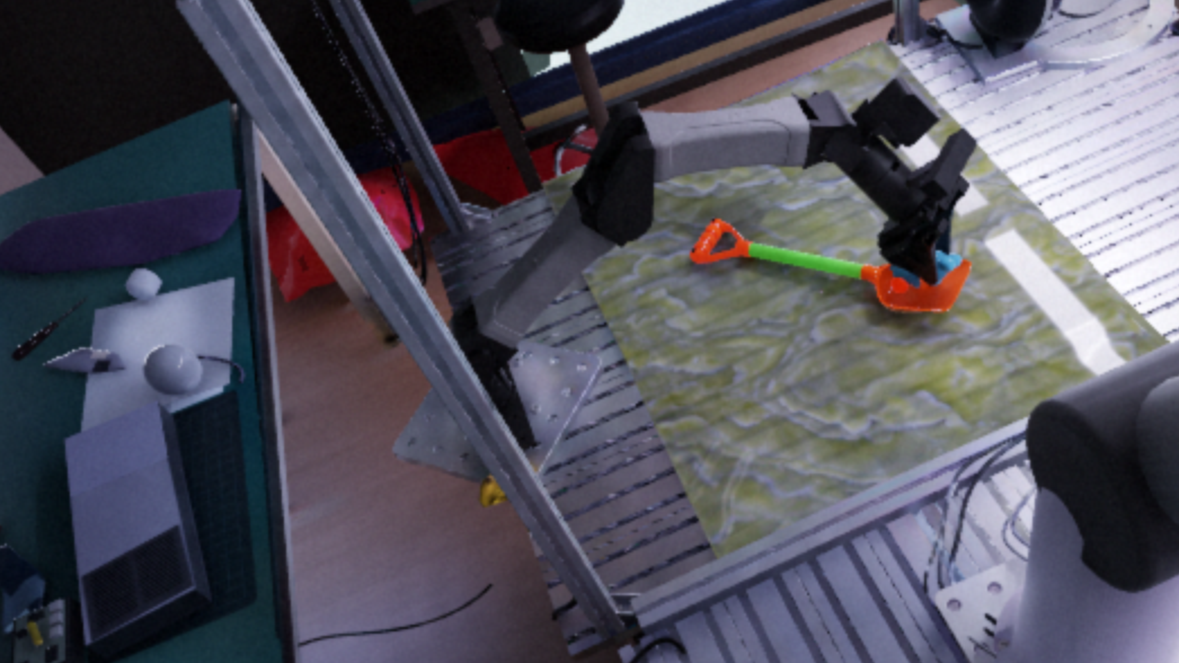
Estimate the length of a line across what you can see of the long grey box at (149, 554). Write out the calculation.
Actual size ≈ 15.9 cm
Opposite edges: (77, 571), (200, 543)
Apparent size = √((200 - 77)² + (571 - 543)²) = 126 px
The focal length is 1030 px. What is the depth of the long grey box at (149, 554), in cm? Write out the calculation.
Distance from the camera = focal length · actual size / apparent size = 1030 · 15.9 / 126 = 130.0 cm
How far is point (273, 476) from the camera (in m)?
1.449
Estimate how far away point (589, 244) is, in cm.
117.5
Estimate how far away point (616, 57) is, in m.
2.989
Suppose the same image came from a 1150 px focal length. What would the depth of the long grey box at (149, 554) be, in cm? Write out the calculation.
Distance from the camera = focal length · actual size / apparent size = 1150 · 15.9 / 126 = 145.1 cm
